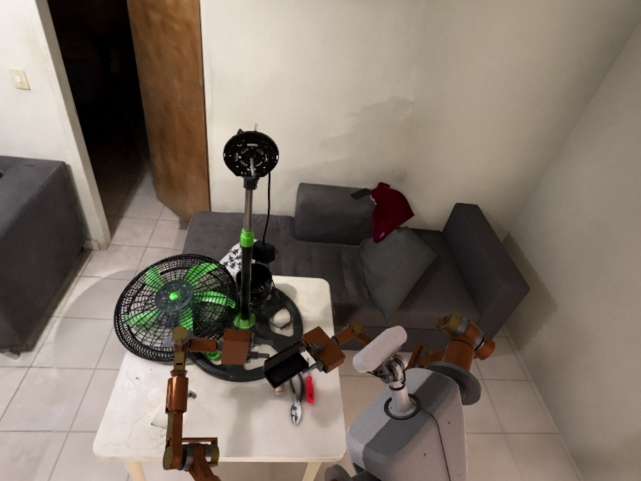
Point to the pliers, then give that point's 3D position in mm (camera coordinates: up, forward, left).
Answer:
(294, 408), at (-622, 1411, 97)

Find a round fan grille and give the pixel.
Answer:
(179,303)

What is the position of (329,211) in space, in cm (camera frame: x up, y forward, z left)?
(18.9, 249.7, -5.7)

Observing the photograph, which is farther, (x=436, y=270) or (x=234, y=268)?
(x=436, y=270)

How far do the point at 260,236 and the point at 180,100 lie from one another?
3.419 ft

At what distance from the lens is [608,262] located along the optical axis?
2.12 meters

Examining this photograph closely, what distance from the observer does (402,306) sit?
7.522 feet

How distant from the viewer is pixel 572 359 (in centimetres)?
230.6

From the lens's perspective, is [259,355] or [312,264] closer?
[259,355]

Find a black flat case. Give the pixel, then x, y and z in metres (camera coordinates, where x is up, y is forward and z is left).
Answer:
[291,369], at (-0.442, 1.307, 0.099)

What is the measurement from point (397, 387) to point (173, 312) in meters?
0.98

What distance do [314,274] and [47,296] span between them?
164.9 centimetres

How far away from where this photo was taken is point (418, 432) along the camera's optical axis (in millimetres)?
846

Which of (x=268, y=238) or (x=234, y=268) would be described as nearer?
(x=234, y=268)

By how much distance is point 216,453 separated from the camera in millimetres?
1093

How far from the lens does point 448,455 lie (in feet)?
3.01

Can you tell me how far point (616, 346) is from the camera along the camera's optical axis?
203.5 cm

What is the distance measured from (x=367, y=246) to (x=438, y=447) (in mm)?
1636

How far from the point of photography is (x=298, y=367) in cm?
131.6

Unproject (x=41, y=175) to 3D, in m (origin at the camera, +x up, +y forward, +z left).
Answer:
(0.380, 2.239, 1.639)
